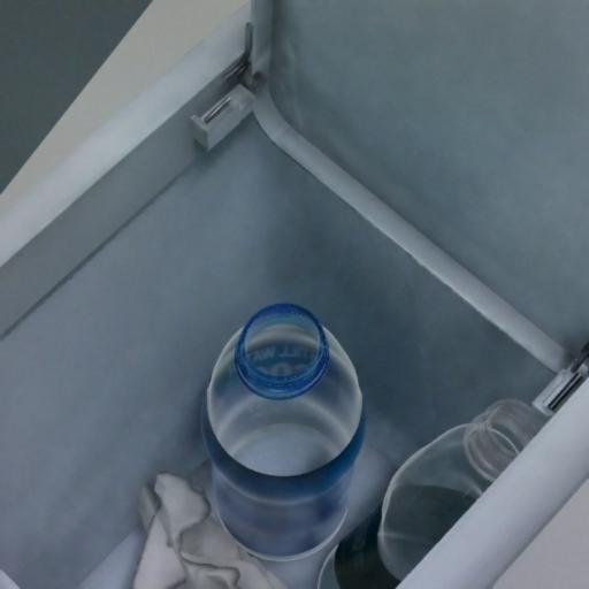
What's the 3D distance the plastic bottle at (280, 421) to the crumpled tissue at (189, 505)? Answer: About 0.143 m
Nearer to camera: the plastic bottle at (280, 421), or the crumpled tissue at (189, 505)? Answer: The plastic bottle
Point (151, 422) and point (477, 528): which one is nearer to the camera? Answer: Point (477, 528)
